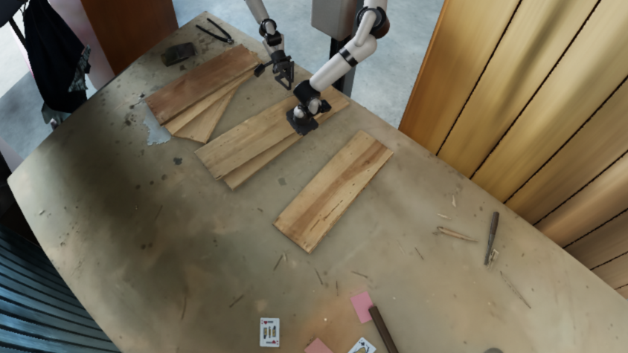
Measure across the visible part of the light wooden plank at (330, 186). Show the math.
True size ≈ 15.7 cm
Edge pixels: (316, 174), (351, 204)
Size in the image = √((351 − 316)² + (204 − 174)²) = 46 px
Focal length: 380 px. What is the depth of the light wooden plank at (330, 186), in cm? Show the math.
Distance = focal length × true size ÷ size in the image = 380 × 15.7 ÷ 46 = 129.7 cm
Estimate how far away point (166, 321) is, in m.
1.023
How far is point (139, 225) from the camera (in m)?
1.144
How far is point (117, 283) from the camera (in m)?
1.047
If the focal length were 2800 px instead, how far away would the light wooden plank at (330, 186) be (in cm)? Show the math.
Distance = focal length × true size ÷ size in the image = 2800 × 15.7 ÷ 46 = 955.7 cm
